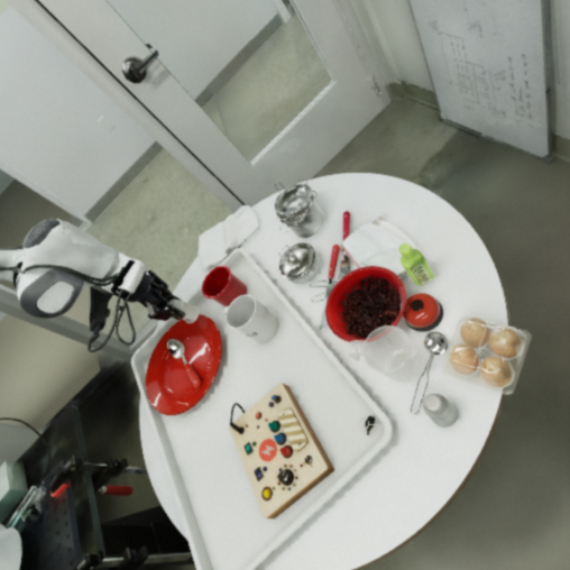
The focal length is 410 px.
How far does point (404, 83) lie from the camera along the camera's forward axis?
206.8 cm

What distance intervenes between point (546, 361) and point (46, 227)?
139.1cm

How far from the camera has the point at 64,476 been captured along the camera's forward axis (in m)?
0.821

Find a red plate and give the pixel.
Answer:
[198, 338]

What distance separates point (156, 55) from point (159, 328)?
1.067m

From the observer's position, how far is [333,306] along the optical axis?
826 mm

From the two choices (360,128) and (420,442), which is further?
(360,128)

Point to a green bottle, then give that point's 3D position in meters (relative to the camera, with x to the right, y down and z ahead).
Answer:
(417, 273), at (0.246, -0.022, 0.750)

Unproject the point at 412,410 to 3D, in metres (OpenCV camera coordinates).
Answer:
(0.218, 0.214, 0.694)

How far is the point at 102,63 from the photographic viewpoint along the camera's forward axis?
1508mm

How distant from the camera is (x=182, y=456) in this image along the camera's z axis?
913 mm

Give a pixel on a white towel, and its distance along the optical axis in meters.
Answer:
(241, 221), 1.170 meters

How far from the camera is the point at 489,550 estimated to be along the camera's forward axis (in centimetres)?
113.0

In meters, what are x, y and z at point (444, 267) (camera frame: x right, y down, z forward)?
(0.308, -0.034, 0.782)

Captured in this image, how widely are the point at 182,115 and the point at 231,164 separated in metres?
0.332

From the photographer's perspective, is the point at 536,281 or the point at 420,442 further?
the point at 536,281

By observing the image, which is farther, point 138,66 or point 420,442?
point 138,66

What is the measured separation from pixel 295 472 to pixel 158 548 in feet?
1.541

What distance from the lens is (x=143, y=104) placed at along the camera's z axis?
165.3cm

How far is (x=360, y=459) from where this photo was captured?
2.209ft

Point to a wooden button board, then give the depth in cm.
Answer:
(286, 454), 73.7 cm
